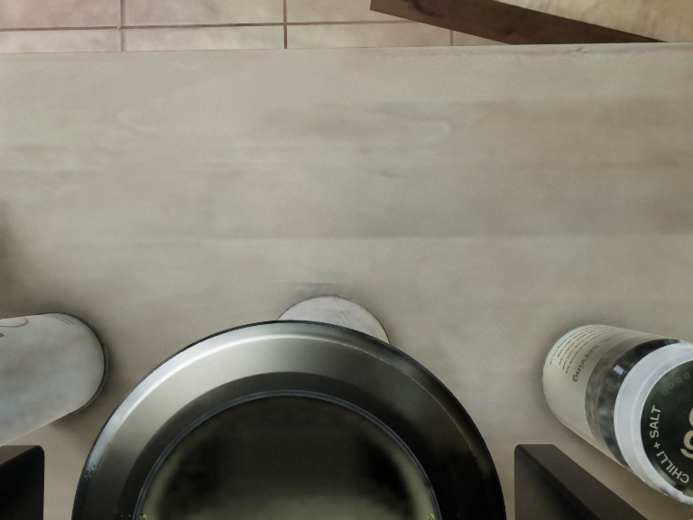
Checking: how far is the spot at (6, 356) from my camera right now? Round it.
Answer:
20 cm.
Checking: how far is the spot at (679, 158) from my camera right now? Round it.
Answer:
27 cm.
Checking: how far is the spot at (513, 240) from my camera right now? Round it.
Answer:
27 cm.
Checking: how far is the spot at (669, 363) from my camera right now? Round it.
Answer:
19 cm.
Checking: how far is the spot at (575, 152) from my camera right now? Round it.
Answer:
27 cm.
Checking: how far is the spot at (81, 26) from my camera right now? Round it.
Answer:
121 cm.
